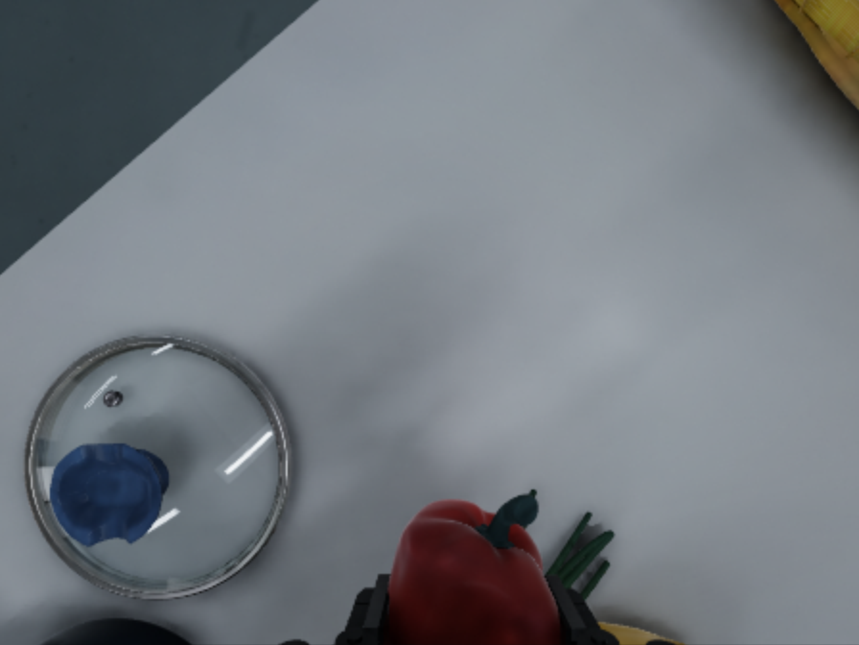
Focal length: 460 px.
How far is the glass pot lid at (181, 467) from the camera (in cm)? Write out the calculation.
True size ≈ 17.4 cm
Edges: (23, 467), (291, 467)
Apparent size = 291 − 23 = 268 px
Depth = focal length × true size ÷ apparent size = 460 × 17.4 ÷ 268 = 29.9 cm
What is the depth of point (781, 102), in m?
0.30
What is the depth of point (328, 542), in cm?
30.9
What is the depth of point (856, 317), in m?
0.31
